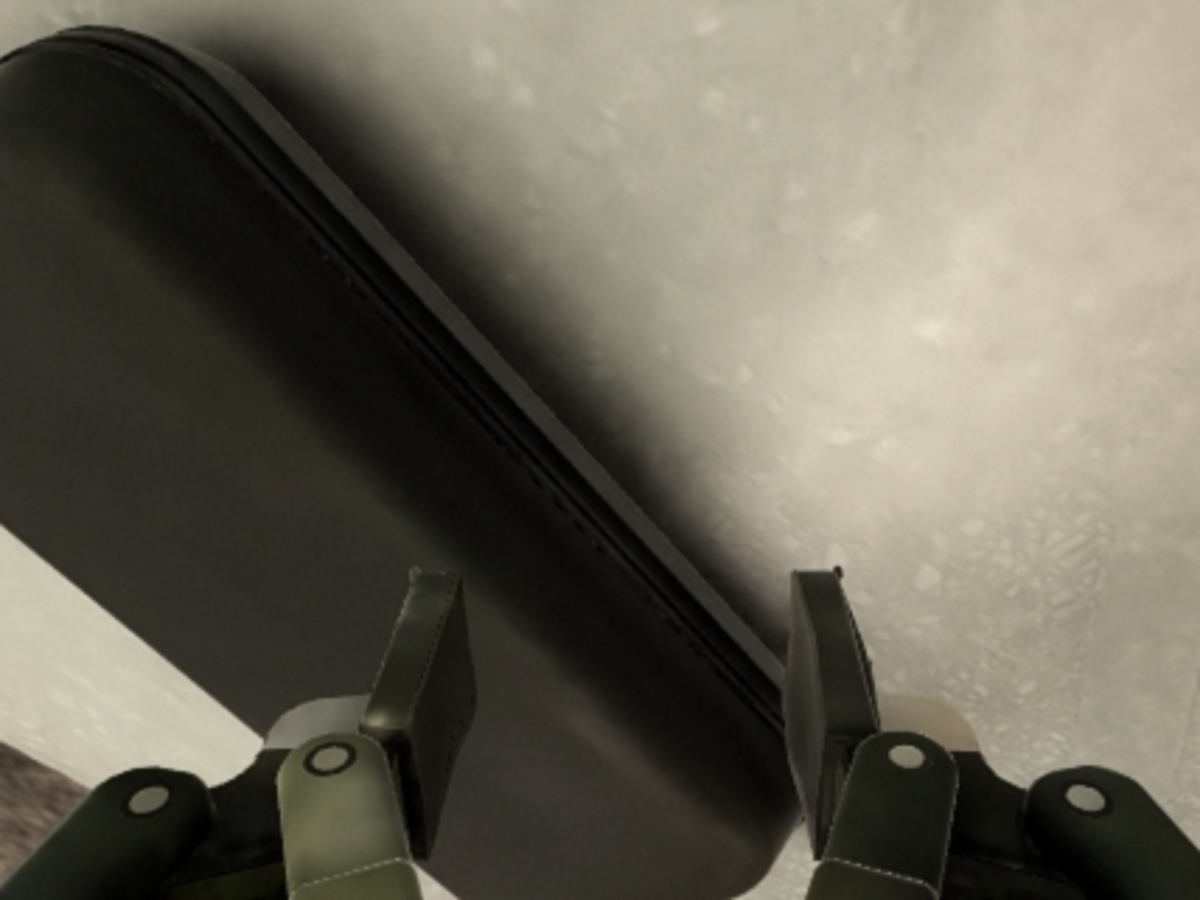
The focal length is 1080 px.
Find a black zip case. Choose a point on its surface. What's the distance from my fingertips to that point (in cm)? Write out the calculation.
Where the fingertips would meet: pixel (630, 620), depth ≈ 17.2 cm
Black zip case: pixel (222, 377), depth ≈ 18.9 cm
Ahead = object depth − fingertip depth = 18.9 − 17.2 = 1.7 cm
Right of the fingertips ≈ -7.2 cm
Down from the fingertips ≈ -4.0 cm
Distance = √(ahead² + right² + down²) = √(1.7² + (-7.2)² + (-4.0)²) = 8.4 cm
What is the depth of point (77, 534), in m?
0.221
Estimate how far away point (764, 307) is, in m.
0.223
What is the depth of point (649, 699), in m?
0.225
